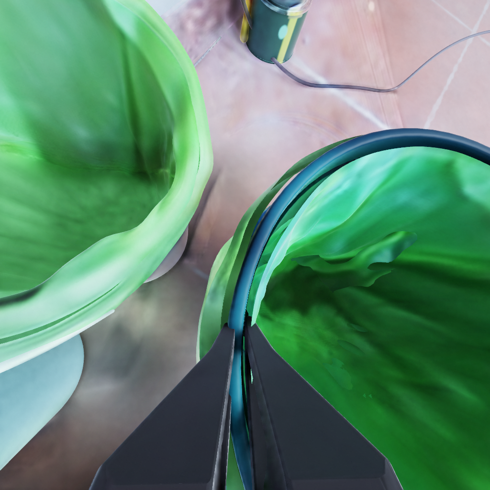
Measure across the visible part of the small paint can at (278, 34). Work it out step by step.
Real span ~ 12.4 cm
Endpoints: (248, 28), (298, 38)
Span in pixels = sqrt((298 - 248)**2 + (38 - 28)**2) = 51 px
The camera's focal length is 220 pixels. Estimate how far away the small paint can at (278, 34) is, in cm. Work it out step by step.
Depth = focal length * real span / span in pixels = 220 * 12.4 / 51 = 53.5 cm
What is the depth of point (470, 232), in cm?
17.6
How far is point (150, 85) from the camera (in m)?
0.192
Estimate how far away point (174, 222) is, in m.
0.145
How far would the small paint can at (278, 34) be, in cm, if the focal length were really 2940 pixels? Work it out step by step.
Depth = focal length * real span / span in pixels = 2940 * 12.4 / 51 = 714.8 cm
